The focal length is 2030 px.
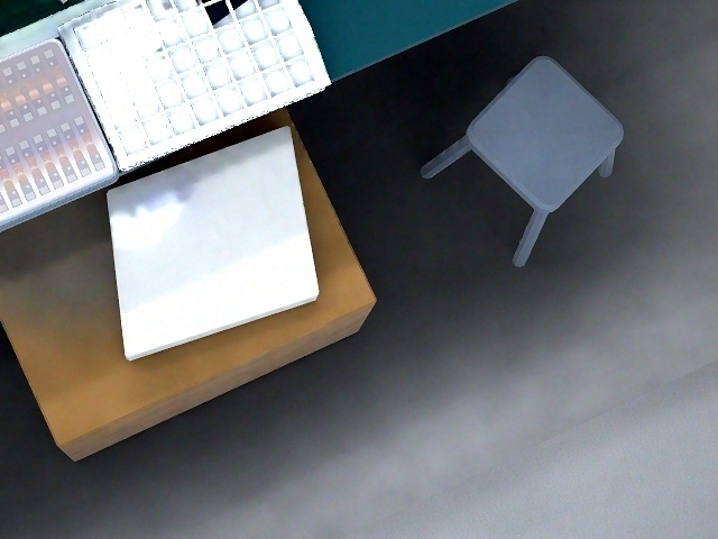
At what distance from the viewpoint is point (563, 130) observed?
183.88 inches

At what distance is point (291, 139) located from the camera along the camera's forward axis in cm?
446.8

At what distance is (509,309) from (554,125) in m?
0.589

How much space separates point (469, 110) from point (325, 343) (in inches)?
28.05

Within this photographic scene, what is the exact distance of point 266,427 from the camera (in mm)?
4976

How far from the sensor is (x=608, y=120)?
4.682 m

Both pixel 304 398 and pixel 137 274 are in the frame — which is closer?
pixel 137 274

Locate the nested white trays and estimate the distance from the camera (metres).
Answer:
[159, 108], 4.245 metres

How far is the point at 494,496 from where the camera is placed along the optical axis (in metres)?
4.992

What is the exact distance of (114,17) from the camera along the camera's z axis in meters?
4.280

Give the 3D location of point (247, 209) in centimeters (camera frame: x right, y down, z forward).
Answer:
(-24.3, -13.1, 443.4)

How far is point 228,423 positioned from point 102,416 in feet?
1.966

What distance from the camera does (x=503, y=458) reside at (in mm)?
5008

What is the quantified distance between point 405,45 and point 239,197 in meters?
0.489

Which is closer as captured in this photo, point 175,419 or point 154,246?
point 154,246

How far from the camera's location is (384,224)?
507.5 centimetres

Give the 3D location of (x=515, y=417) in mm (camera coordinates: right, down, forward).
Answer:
(387, 364, 5026)

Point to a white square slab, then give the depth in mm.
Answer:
(230, 239), 4421 mm

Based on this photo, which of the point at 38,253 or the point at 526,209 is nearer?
the point at 38,253
